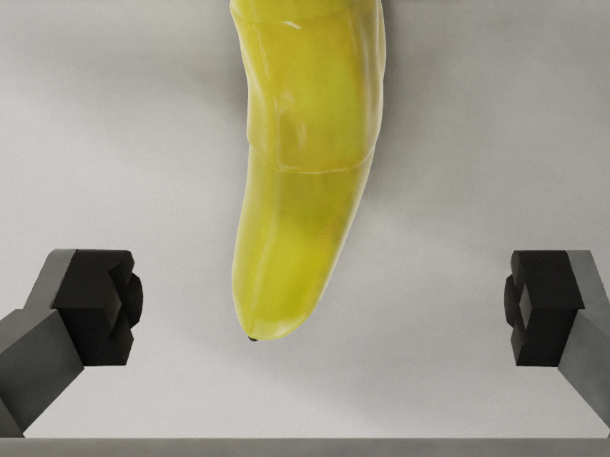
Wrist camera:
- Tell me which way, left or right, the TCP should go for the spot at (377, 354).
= right
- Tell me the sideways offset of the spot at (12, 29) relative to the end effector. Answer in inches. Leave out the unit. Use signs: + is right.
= -3.5
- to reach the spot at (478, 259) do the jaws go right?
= Yes
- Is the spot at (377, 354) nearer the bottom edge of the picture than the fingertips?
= Yes
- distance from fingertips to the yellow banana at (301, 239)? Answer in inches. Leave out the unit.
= 2.2
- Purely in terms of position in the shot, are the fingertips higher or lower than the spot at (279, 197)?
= Lower
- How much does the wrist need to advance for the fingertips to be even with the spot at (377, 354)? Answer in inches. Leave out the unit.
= 3.1
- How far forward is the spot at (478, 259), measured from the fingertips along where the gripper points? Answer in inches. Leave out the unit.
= 3.1
